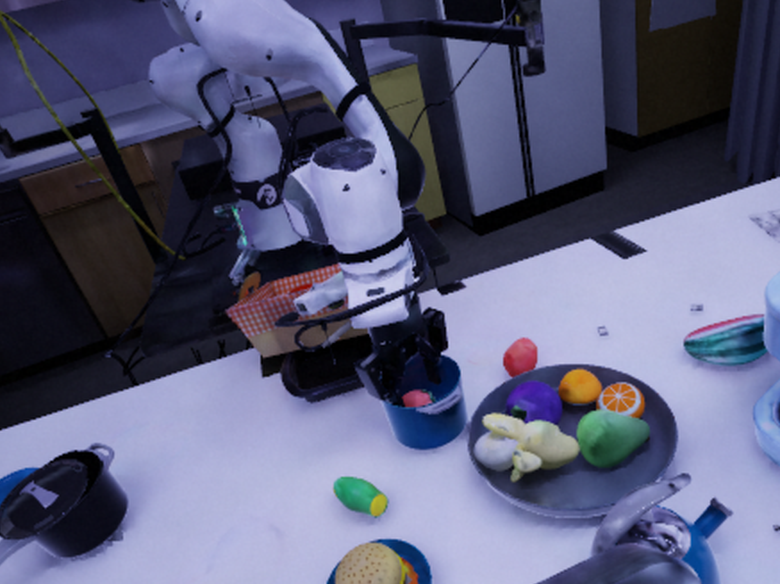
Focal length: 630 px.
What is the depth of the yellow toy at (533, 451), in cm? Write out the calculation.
True span: about 11.4 cm
Endpoints: (476, 443), (574, 458)
Span in the image = sqrt((574 - 476)^2 + (458 - 443)^2) = 99 px
Distance from the camera = focal length * true span / span in the image = 630 * 11.4 / 99 = 72.5 cm
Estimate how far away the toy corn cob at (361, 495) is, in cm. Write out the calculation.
True span: about 6.8 cm
Endpoints: (334, 487), (387, 504)
Span in the image = sqrt((387 - 334)^2 + (504 - 487)^2) = 56 px
Distance from the camera = focal length * true span / span in the image = 630 * 6.8 / 56 = 76.5 cm
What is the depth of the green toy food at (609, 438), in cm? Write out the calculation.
True span: about 8.5 cm
Endpoints: (578, 438), (649, 438)
Span in the image = 649 - 578 = 71 px
Distance from the camera = focal length * true span / span in the image = 630 * 8.5 / 71 = 75.4 cm
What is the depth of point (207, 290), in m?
1.283
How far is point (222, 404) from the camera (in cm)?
100.6
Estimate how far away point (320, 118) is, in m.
1.931
